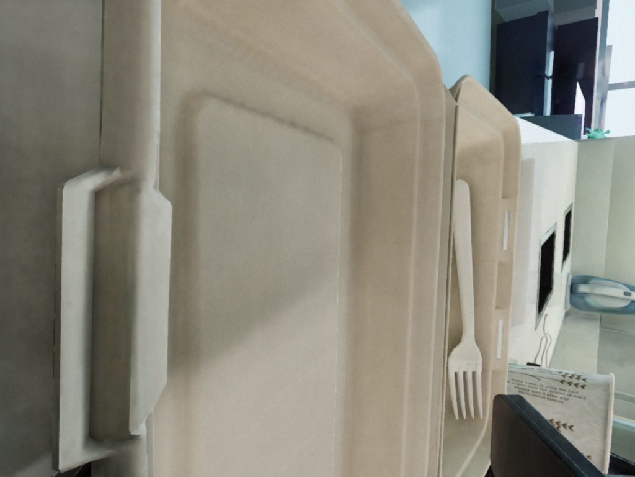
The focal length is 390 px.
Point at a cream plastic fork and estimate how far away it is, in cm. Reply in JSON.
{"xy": [459, 363], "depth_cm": 28.8}
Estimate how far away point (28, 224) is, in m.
0.085
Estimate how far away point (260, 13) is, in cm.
9.0
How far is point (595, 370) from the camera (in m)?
1.001
